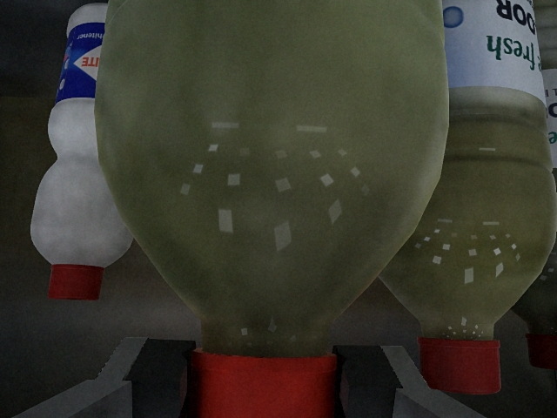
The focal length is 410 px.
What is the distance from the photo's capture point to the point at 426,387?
0.240 ft

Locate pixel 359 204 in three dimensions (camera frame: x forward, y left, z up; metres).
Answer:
(0.068, -0.013, 0.001)

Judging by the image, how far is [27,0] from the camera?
310 mm

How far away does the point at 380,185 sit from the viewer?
0.07 meters

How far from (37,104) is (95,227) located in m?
0.29

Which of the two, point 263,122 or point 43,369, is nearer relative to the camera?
point 263,122

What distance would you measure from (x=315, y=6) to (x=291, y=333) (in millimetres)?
56

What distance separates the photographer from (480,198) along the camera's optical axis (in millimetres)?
143

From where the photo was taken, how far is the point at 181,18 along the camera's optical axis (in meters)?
0.07

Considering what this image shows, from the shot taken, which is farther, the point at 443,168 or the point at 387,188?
the point at 443,168

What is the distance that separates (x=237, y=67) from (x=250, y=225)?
0.02 meters

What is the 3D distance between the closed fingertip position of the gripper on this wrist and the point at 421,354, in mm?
99

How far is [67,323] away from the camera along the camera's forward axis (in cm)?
41.1

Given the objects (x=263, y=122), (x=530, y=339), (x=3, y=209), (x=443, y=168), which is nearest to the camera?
(x=263, y=122)

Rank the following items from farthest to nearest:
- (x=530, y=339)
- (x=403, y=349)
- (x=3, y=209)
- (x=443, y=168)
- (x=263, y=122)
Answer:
1. (x=3, y=209)
2. (x=530, y=339)
3. (x=443, y=168)
4. (x=403, y=349)
5. (x=263, y=122)

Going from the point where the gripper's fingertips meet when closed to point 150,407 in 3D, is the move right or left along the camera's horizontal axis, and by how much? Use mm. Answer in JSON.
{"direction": "left", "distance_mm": 19}

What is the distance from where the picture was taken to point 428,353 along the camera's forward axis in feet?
0.53

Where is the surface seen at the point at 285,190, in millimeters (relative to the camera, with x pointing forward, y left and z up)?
(64, -1, 3)

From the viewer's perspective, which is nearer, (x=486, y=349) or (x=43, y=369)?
(x=486, y=349)

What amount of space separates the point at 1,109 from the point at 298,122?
0.52m

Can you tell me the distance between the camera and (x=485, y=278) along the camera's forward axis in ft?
0.48

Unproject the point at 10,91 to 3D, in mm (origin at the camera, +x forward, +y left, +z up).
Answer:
(442, 286, 126)

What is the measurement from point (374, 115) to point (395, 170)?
0.01 m

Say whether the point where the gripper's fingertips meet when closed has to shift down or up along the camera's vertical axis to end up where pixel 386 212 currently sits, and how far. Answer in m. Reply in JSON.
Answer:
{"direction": "up", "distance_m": 0.035}

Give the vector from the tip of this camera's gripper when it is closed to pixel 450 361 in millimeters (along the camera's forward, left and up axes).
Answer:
(63, -68, -22)

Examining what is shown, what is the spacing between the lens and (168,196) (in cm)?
6.8

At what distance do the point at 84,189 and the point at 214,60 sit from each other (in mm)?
234
